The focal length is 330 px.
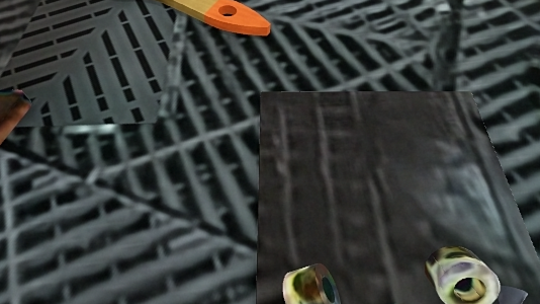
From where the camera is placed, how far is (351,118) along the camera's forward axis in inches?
6.76

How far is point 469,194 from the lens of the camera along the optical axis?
153mm

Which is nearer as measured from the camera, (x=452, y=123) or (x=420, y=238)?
(x=420, y=238)

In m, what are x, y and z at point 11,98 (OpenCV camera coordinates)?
(-0.139, -0.028, 0.159)

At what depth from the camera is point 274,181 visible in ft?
0.491

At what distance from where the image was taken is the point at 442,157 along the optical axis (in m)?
0.162

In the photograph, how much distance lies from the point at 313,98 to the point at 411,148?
0.168 ft

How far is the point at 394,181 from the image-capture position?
15.4 cm

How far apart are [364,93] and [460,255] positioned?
90 millimetres

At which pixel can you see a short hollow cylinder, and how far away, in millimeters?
[301, 291], 108 millimeters

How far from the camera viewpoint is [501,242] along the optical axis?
0.143m

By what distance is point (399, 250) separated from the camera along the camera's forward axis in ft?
0.450

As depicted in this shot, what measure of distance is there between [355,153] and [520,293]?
75 mm

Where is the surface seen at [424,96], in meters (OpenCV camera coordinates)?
(0.075, -0.027, 0.182)

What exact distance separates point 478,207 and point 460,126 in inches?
1.64

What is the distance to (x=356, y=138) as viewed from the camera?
165mm
